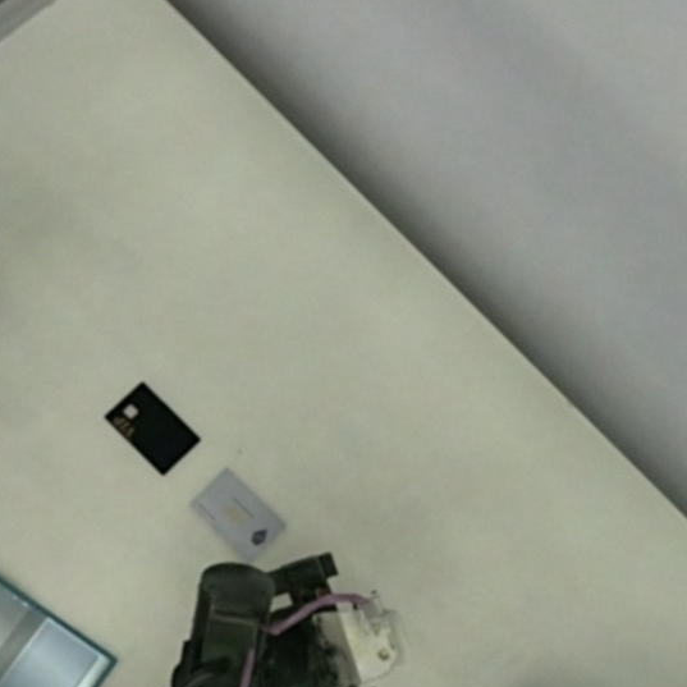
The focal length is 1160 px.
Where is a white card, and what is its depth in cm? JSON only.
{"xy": [248, 537], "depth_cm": 116.0}
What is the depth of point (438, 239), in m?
1.349
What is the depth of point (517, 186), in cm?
112.4
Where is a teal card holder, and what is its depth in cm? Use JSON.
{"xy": [15, 674], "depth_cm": 108.3}
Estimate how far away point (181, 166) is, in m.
1.236
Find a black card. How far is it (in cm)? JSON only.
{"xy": [156, 443], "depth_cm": 116.4}
